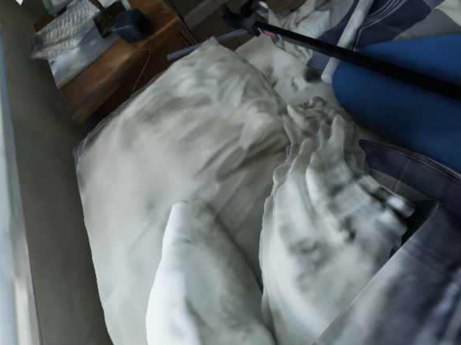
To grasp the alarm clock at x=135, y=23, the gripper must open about 103 mm.
